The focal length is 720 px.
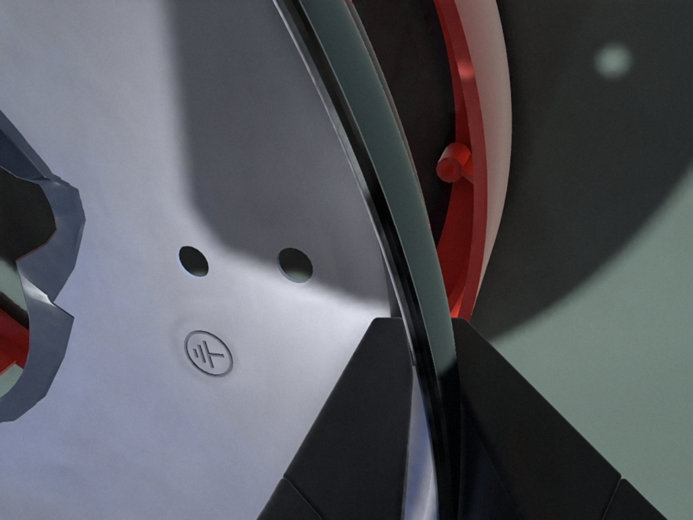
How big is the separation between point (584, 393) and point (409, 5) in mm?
113

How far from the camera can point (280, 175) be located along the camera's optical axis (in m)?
0.095

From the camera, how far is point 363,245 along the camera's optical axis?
9.5cm

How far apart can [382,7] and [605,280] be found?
87 millimetres

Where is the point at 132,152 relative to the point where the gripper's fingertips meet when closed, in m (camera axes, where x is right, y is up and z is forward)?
(-0.039, 0.027, 0.004)

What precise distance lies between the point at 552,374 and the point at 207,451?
109mm

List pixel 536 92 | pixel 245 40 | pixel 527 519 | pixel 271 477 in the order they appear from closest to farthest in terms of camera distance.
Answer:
pixel 527 519 < pixel 245 40 < pixel 271 477 < pixel 536 92

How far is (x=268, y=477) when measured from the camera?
12.6cm

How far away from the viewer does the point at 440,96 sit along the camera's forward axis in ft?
0.570

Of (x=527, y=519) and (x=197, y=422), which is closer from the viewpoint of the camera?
(x=527, y=519)

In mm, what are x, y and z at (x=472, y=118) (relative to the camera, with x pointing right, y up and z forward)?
(23, 25, 130)

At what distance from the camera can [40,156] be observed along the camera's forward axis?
11.0 centimetres

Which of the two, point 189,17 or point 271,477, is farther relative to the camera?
point 271,477

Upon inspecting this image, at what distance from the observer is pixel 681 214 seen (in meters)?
0.169

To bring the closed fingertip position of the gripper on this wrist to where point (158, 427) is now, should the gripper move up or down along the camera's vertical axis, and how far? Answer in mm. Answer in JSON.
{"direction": "down", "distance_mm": 18}

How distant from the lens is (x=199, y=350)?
0.117 m

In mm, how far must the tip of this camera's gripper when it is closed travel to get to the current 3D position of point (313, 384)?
20

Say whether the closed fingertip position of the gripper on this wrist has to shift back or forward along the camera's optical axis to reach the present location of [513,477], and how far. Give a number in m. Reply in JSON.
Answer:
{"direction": "back", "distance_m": 0.035}

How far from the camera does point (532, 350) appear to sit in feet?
0.651

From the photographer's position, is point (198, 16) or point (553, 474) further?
point (198, 16)

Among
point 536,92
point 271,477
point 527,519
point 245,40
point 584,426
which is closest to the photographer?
point 527,519

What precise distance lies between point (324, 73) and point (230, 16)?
0.038 meters

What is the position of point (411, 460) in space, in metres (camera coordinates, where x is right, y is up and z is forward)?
(0.010, -0.030, 0.109)

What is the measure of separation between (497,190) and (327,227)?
2.53 inches

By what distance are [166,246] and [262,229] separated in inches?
0.70

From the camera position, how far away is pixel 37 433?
0.148 metres

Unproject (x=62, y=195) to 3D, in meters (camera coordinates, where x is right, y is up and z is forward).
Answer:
(-0.044, 0.010, 0.112)
